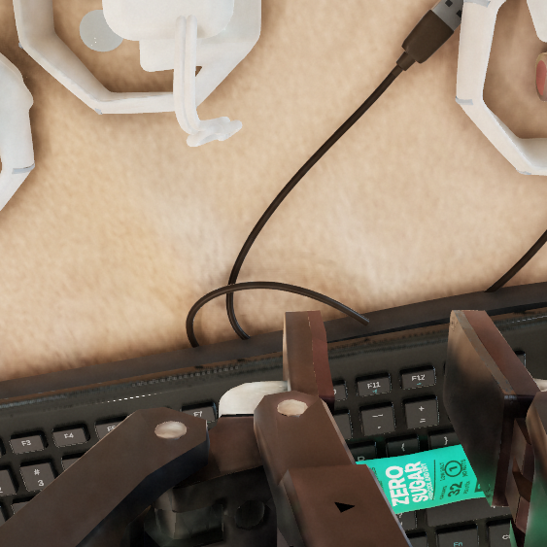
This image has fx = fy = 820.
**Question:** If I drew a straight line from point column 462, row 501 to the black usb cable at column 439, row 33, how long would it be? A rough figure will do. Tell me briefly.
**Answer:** Around 21 cm.

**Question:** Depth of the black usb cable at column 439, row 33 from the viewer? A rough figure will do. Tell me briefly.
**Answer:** I'd estimate 32 cm.

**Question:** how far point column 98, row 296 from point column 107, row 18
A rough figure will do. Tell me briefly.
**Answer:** Best guess: 17 cm.

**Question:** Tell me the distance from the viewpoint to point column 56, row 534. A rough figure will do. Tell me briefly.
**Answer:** Approximately 9 cm.

